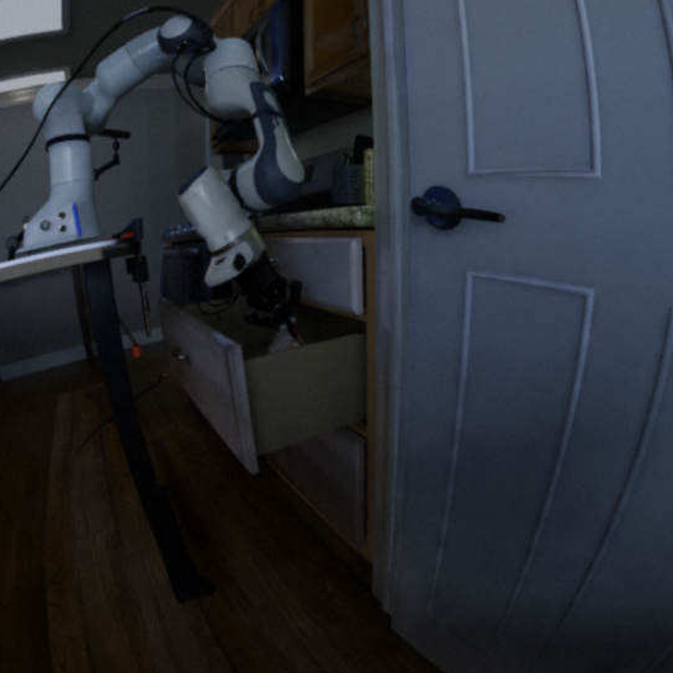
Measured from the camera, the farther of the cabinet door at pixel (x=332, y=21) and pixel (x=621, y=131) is the cabinet door at pixel (x=332, y=21).
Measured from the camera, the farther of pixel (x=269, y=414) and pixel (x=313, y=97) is pixel (x=313, y=97).
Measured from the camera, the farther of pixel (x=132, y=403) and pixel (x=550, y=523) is pixel (x=132, y=403).
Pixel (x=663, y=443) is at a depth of 28.9 centimeters.
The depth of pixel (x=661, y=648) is 26.0 centimeters.
